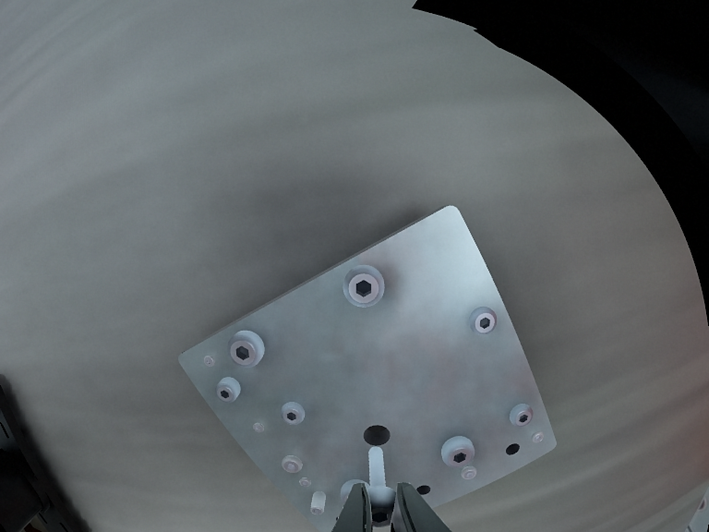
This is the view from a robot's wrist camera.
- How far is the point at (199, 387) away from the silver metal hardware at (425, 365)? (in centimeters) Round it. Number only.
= 8
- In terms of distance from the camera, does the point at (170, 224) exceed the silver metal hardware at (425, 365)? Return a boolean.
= True
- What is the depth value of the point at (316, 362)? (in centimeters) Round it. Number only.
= 11
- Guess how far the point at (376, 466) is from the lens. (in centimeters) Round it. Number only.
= 10
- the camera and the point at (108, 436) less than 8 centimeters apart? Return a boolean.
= False
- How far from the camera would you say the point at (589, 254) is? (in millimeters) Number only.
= 143
